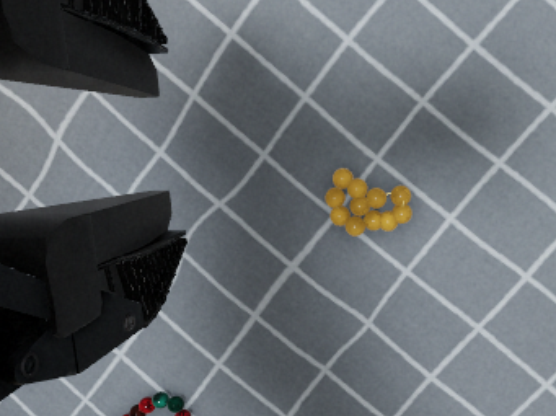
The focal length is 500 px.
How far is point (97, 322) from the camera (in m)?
0.131
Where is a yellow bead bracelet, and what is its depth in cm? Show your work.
Pixel: (343, 177)
Edges: (326, 195), (409, 220)
Apparent span = √((409 − 326)² + (220 − 195)²) = 87 px
Physical span ≈ 4.7 cm
Depth = focal length × physical span ÷ apparent span = 500 × 4.7 ÷ 87 = 27.0 cm
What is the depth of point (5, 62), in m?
0.109
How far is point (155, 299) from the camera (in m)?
0.162
